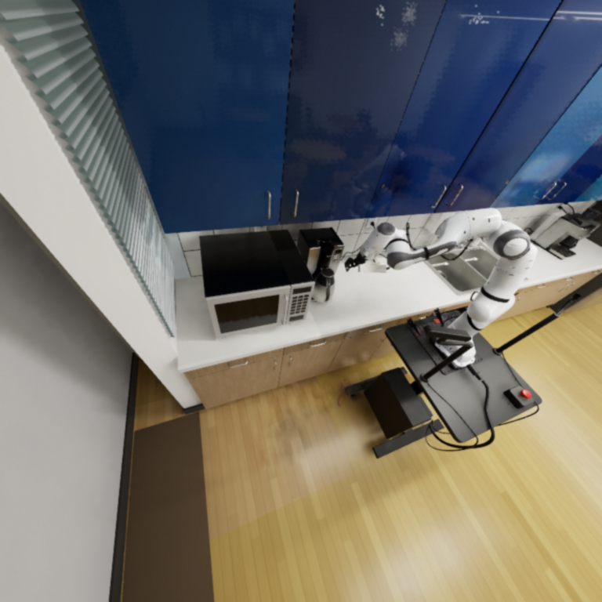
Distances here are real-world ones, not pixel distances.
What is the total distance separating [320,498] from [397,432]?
66.1 centimetres

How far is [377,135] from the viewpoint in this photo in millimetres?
844

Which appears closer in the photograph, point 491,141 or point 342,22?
point 342,22

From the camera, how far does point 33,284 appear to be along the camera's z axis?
1.011 meters

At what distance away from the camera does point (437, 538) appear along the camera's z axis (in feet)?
4.843

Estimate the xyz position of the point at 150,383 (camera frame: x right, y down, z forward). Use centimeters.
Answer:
(-119.4, 65.4, 184.1)

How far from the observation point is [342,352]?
1.750 m

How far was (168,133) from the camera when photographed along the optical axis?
64.8 cm

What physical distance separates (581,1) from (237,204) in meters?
1.280

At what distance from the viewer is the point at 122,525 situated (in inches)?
51.24

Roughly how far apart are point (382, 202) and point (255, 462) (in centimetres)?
179.6

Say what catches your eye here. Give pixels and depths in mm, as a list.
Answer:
- wooden cabinet door (320, 356): 1660 mm
- steel coffee carafe (324, 290): 1412 mm
- cupboard door (368, 58): 670 mm
- microwave (259, 271): 1129 mm

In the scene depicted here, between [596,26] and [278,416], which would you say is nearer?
[596,26]

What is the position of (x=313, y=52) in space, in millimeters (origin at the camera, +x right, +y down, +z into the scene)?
(32, -665, 621)

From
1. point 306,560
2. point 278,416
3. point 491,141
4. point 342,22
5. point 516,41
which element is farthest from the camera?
point 278,416

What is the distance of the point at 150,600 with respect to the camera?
117.8cm

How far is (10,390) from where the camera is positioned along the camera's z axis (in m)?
0.823

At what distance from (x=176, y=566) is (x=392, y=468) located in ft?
4.662
